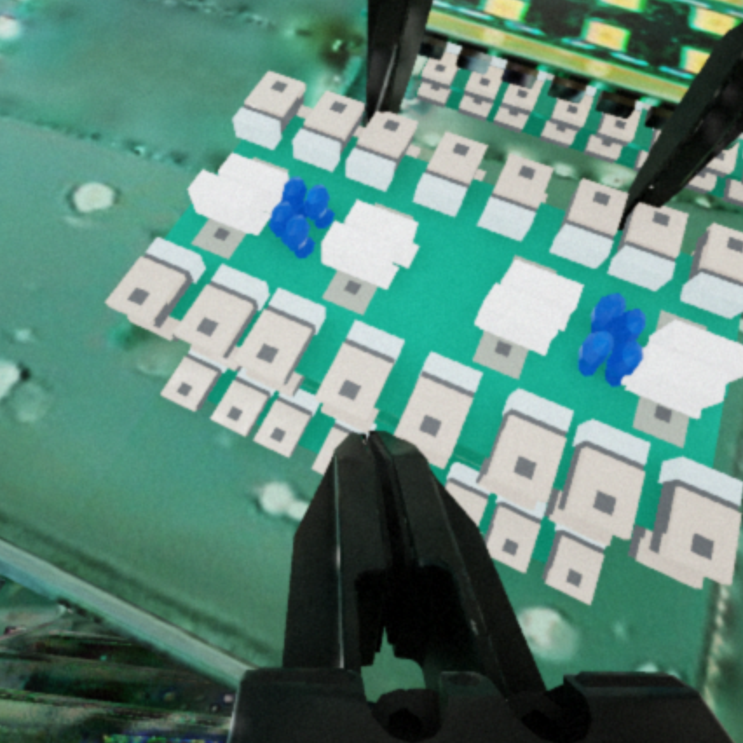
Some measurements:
[INFO] camera range to the spot at <456, 184>: 4.7 inches
[INFO] gripper tip distance to the spot at <470, 100>: 7.4 inches
[INFO] the spot at <456, 184> lateral side vs the fingertips: Right
